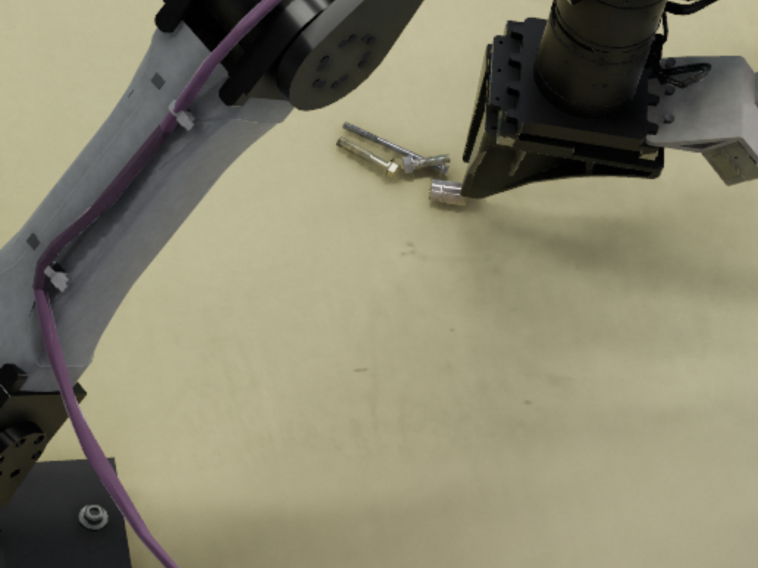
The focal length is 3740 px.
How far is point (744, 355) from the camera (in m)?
2.097
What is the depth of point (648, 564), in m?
2.002
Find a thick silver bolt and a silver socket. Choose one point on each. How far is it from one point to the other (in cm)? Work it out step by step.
Thick silver bolt: at (392, 169), depth: about 211.7 cm
Silver socket: at (447, 195), depth: about 211.3 cm
Difference in the image plane: about 3.4 cm
Depth difference = 211.7 - 211.3 = 0.4 cm
Distance = sqrt(difference in the image plane^2 + depth difference^2) = sqrt(3.4^2 + 0.4^2) = 3.4 cm
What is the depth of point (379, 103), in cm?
215.7
